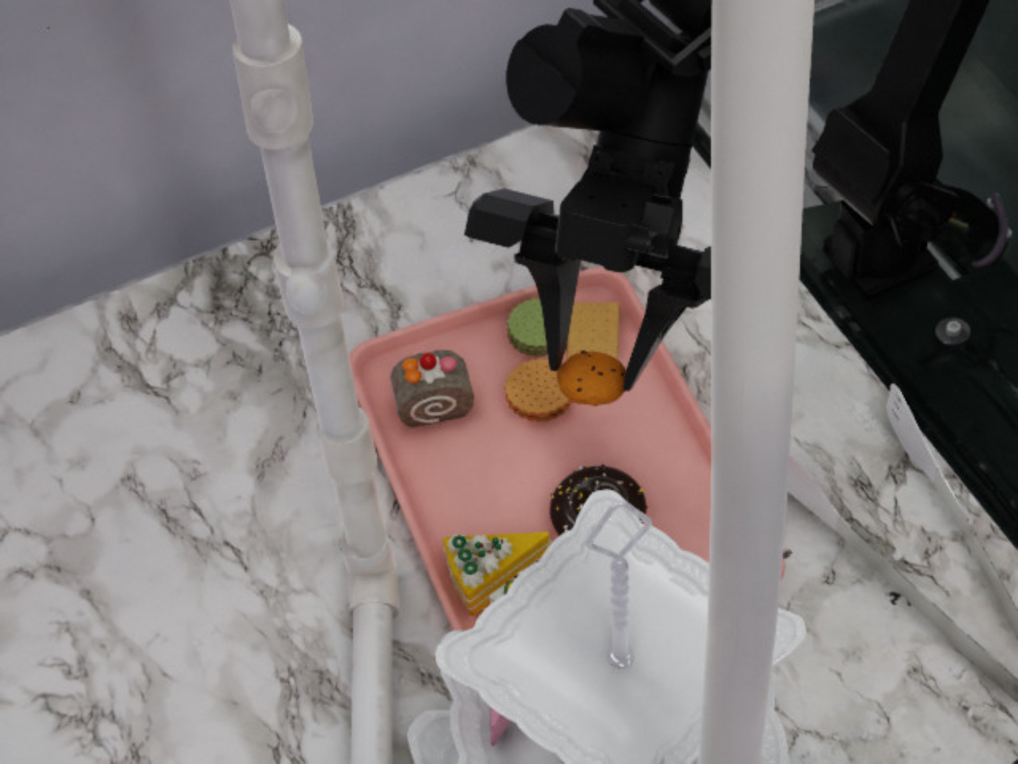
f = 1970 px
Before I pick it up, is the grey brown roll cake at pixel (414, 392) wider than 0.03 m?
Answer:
Yes
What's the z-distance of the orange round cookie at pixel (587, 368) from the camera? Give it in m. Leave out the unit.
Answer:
1.2
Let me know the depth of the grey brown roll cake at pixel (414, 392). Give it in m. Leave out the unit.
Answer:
1.4
